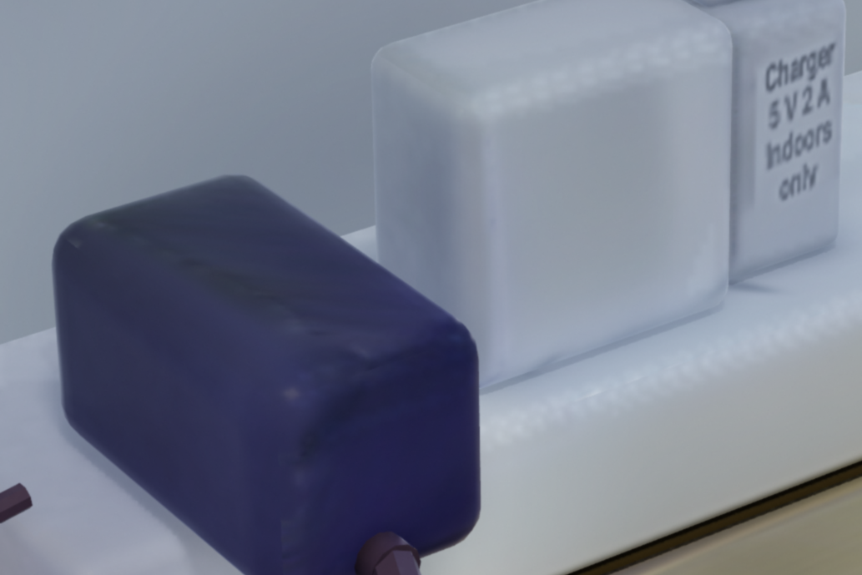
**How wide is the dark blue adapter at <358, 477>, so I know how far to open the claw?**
My estimate is 4.2 cm.

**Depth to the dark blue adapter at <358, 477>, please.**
Maybe 47.8 cm.

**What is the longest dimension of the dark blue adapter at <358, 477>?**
Looks like 6.9 cm.

